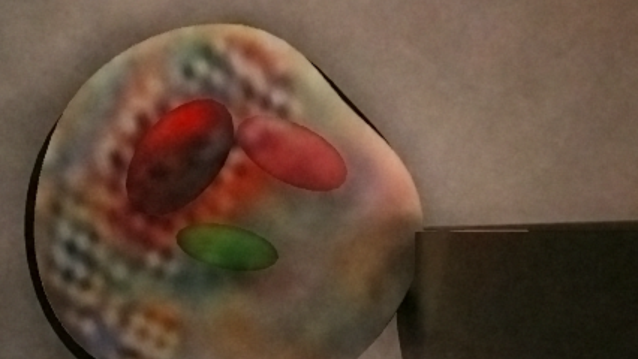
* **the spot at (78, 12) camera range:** 4.2 inches
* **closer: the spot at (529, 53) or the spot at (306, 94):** The spot at (306, 94)
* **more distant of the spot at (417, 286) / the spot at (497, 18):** The spot at (497, 18)
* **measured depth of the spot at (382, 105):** 4.4 inches
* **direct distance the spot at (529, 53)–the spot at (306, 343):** 1.7 inches
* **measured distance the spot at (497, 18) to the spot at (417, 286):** 1.4 inches
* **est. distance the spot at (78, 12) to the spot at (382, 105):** 1.4 inches
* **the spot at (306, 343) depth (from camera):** 3.3 inches
